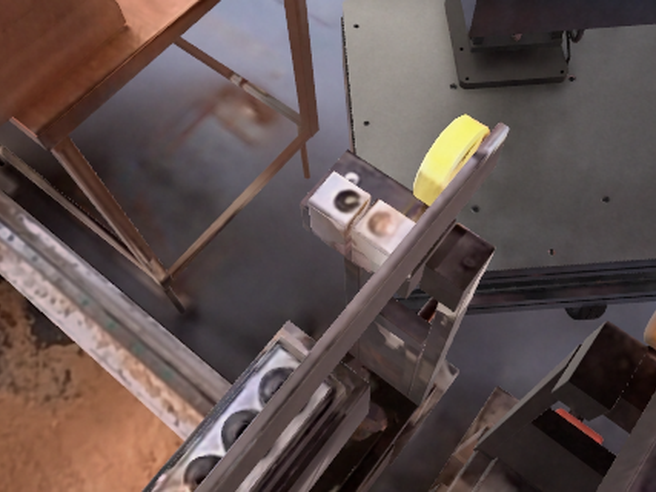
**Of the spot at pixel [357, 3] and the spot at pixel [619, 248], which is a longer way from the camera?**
the spot at pixel [357, 3]

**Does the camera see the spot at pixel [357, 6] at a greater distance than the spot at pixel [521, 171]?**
yes

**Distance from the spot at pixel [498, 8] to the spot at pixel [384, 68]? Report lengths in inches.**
18.6 in

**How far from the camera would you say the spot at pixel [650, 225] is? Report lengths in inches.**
35.1 in

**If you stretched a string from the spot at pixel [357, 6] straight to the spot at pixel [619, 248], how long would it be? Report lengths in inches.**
22.8 in

